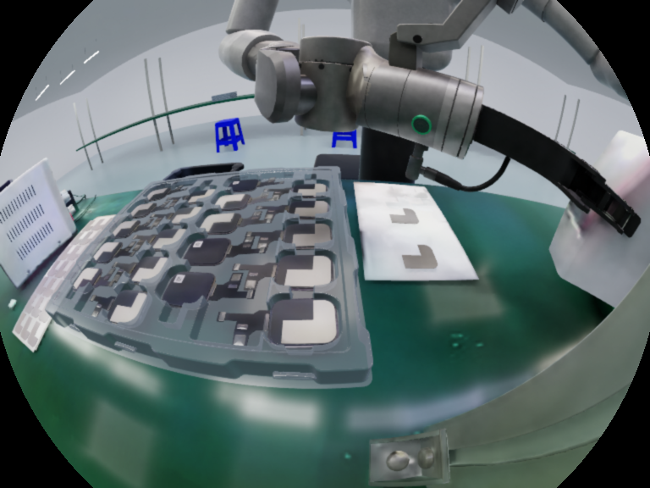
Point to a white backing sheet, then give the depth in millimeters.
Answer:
(385,262), 204 millimeters

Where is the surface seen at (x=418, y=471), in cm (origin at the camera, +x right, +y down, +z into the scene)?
(5.1, 12.3, 7.5)

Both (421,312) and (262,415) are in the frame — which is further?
(421,312)

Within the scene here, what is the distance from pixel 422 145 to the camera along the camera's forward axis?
0.15m

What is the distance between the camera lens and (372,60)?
0.12 meters

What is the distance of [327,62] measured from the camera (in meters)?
0.13

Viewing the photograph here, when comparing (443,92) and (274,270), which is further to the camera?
(274,270)

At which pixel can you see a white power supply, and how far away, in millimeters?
(65, 224), 216 millimeters

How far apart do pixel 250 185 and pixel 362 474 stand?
1.073 ft

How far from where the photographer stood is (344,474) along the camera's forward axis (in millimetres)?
80

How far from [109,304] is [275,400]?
0.561 ft

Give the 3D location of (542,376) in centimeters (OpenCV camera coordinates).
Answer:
(5.8, 3.6, 3.5)

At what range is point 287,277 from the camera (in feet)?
0.57

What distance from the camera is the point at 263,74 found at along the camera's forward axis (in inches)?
5.43

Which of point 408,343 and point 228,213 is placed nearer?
point 408,343

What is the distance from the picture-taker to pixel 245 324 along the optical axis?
5.55 inches

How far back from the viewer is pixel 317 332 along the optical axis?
13.8cm

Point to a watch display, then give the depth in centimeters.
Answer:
(315, 324), 14.3 centimeters

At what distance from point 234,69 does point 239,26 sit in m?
0.12

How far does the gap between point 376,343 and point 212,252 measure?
159 millimetres
